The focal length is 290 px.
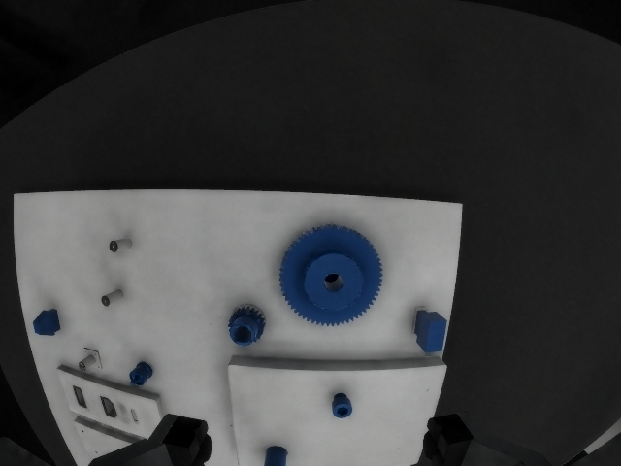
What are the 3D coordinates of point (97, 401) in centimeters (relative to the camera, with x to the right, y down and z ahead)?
(-18.9, 14.9, 18.0)

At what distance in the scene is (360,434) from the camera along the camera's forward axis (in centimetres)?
17.9

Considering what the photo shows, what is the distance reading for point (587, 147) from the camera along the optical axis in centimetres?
18.5

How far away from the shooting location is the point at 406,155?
185 millimetres

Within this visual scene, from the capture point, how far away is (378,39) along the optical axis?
177 mm

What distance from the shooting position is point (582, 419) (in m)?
0.214

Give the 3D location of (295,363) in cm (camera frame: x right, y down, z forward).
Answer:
(-1.0, 8.7, 18.1)

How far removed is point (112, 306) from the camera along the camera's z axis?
182mm

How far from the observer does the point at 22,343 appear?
0.632 feet

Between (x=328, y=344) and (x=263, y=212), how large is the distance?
0.317 ft

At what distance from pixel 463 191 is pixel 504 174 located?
4.2 centimetres

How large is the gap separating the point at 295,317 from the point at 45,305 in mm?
230

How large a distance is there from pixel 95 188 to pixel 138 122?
6.2 centimetres

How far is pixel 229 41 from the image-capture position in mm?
176
